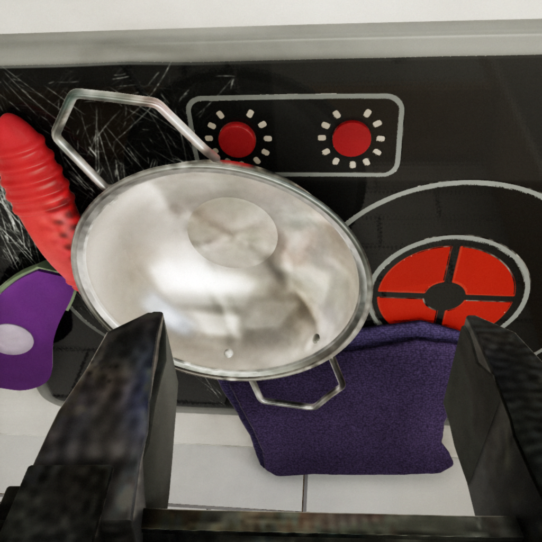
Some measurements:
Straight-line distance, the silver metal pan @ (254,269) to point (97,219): 66 mm.
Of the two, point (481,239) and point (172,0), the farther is point (481,239).
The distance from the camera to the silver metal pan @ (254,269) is 221 mm.
